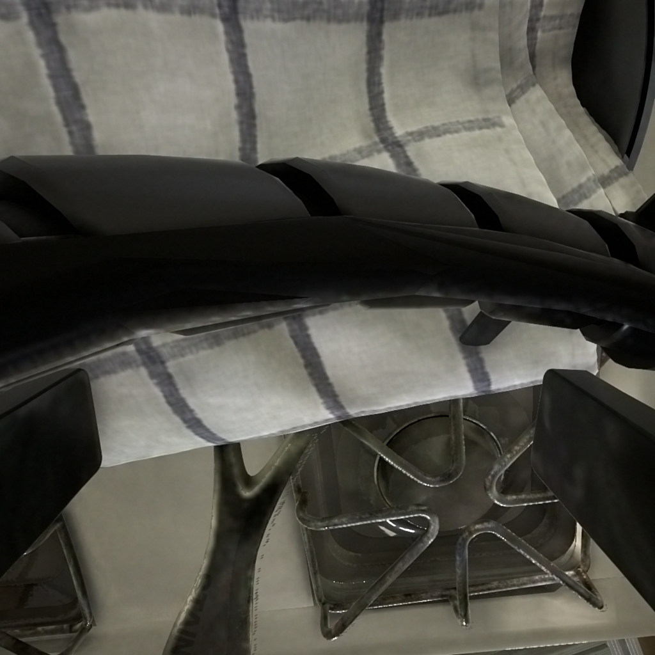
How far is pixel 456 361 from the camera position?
9.9 centimetres

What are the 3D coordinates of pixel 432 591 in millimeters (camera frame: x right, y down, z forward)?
(82, 205, 307)

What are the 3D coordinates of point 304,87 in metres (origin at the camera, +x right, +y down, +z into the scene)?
(-0.006, -0.062, 0.102)

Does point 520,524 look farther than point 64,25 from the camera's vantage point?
Yes

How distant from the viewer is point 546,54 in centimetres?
11.7

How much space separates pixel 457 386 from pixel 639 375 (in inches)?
9.59

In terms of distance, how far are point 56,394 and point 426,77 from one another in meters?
0.114

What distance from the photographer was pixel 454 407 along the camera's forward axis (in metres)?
0.231

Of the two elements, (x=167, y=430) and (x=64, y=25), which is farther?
(x=167, y=430)

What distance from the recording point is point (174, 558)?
30.2 cm

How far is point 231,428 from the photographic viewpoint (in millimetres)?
108

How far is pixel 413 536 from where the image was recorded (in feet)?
1.067

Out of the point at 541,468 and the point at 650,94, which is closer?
the point at 541,468

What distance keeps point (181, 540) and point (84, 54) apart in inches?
12.30

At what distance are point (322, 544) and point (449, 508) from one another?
103 millimetres

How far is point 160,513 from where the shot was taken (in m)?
0.291

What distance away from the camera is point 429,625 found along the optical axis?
1.026 feet
